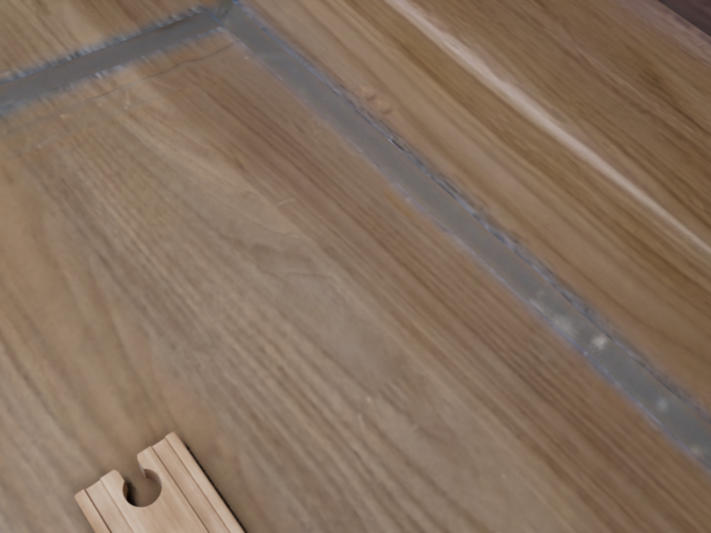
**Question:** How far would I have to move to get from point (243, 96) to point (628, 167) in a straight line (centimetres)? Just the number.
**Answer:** 21.7

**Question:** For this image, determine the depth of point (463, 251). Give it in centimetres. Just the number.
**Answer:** 33.0

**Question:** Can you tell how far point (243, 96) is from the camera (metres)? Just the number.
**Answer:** 0.363

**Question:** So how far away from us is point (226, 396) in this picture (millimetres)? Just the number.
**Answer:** 269

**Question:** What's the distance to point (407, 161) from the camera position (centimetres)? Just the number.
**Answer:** 35.7

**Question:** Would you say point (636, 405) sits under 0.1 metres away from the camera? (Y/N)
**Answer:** N

